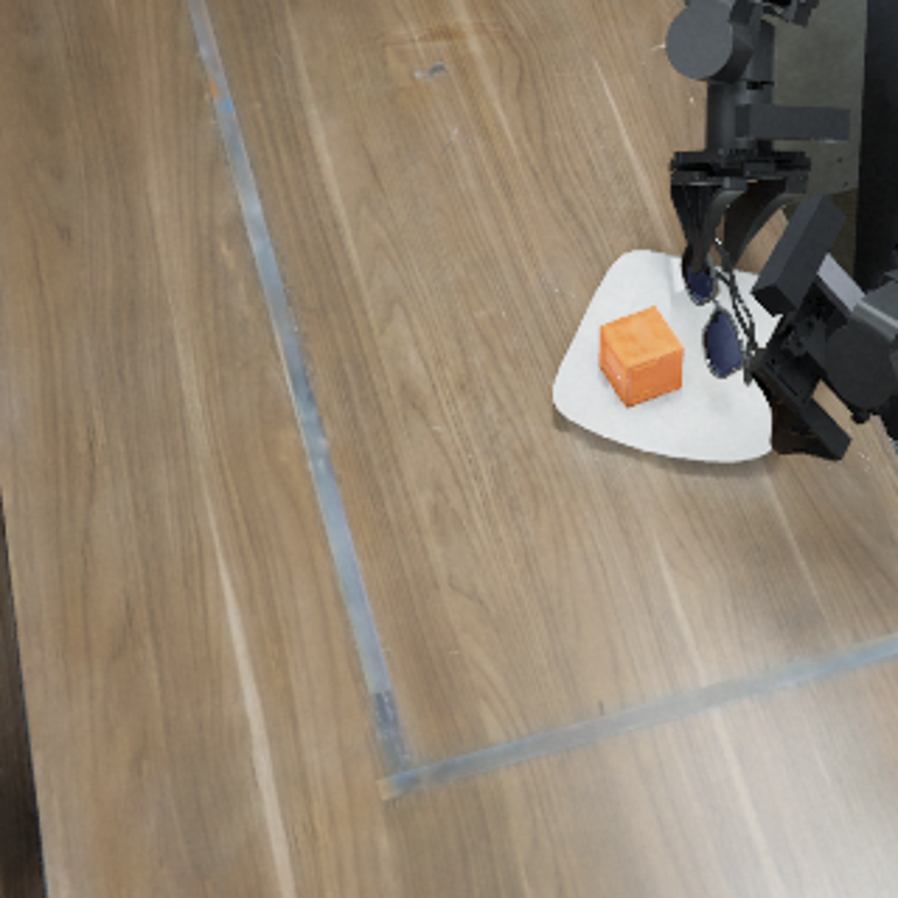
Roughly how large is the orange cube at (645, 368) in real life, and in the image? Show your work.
Real span ≈ 7.5 cm
Endpoints: (625, 317), (657, 398)
Apparent span = sqrt((657 - 625)^2 + (398 - 317)^2) = 87 px
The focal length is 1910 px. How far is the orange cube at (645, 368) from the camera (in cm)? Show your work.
Distance from the camera = focal length * real span / apparent span = 1910 * 7.5 / 87 = 164.7 cm
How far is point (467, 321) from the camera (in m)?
1.722
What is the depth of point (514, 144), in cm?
185.3
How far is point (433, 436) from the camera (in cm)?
164.6
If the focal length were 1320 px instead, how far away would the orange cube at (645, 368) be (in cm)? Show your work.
Distance from the camera = focal length * real span / apparent span = 1320 * 7.5 / 87 = 113.8 cm
